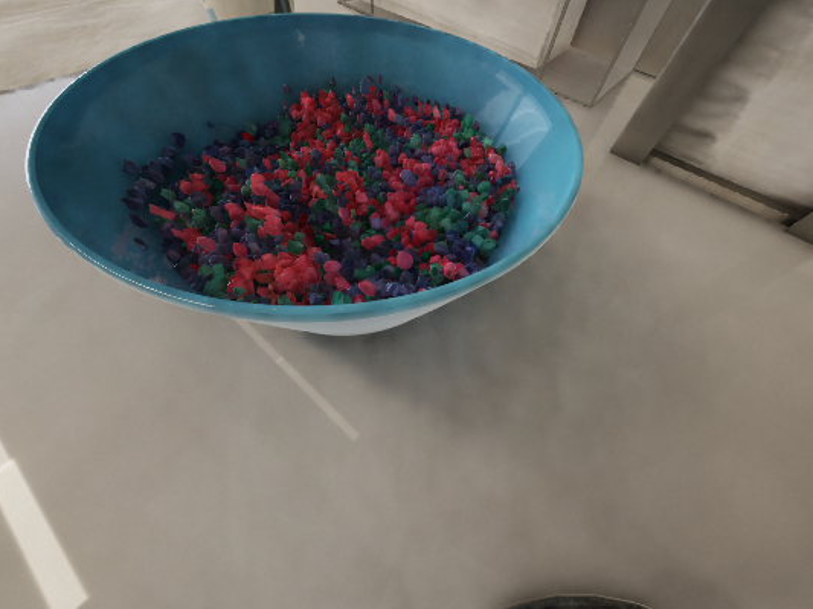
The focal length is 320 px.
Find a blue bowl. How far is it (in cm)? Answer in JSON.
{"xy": [188, 83], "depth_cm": 14.1}
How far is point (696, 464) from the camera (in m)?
0.120
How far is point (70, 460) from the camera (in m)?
0.106
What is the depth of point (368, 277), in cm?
11.0
